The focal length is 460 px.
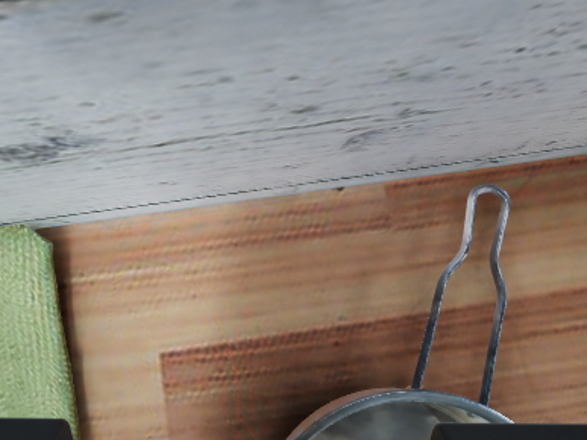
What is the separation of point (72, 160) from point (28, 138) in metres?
0.015

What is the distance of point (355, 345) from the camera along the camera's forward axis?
0.544 ft

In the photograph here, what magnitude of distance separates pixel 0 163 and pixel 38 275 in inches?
2.57

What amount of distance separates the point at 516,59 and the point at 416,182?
0.089 m

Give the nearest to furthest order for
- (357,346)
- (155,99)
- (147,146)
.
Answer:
(155,99), (147,146), (357,346)

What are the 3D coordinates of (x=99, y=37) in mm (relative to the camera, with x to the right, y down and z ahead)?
(-26, -24, 61)

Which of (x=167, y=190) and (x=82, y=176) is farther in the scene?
(x=167, y=190)

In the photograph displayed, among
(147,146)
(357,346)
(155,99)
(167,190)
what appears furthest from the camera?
(357,346)

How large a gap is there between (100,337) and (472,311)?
0.438ft

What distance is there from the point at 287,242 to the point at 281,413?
0.198ft

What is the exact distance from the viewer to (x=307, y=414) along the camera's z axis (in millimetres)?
160

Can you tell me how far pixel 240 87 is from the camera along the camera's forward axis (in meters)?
0.082

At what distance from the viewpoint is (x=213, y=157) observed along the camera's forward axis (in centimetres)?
11.7

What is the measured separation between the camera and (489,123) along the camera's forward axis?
0.419 feet

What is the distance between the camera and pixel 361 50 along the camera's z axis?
0.254 ft

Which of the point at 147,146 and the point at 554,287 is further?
the point at 554,287

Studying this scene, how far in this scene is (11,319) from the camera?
0.149 m

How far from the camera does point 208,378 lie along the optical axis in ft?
0.523

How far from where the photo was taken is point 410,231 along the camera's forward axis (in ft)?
0.574

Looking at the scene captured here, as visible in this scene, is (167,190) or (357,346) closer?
(167,190)

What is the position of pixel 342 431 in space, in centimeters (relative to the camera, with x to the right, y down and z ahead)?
(1.6, 7.3, 15.9)

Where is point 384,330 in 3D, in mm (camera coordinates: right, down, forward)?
(32, 40, 168)

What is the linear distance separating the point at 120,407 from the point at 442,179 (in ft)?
0.469
